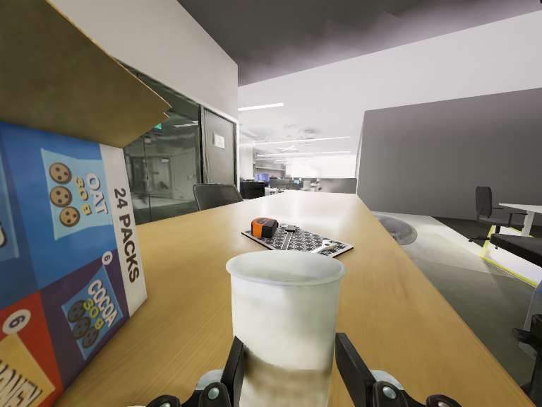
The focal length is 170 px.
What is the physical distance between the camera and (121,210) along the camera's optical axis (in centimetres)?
22.6

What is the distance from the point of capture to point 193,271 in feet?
1.15

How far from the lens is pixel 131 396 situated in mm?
151

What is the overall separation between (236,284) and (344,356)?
0.257ft

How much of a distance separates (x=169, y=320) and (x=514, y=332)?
1.584 feet

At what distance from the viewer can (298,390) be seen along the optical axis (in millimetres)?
98

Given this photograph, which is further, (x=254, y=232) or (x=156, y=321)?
(x=254, y=232)

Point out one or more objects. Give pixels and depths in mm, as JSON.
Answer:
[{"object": "tape measure", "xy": [267, 225], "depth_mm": 527}, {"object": "cup", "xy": [284, 330], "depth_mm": 96}]

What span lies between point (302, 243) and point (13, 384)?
1.515ft

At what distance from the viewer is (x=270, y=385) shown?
9.9 cm

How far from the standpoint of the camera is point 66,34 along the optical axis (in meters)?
0.09

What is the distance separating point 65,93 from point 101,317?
0.734 feet

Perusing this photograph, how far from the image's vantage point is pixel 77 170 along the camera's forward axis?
0.17m

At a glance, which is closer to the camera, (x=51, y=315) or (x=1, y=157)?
(x=1, y=157)

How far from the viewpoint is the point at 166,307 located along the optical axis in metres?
0.26

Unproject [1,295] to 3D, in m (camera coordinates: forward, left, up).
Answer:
(0.115, 0.183, -0.062)

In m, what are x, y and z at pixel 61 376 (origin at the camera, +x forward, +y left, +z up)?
(0.151, 0.187, -0.154)
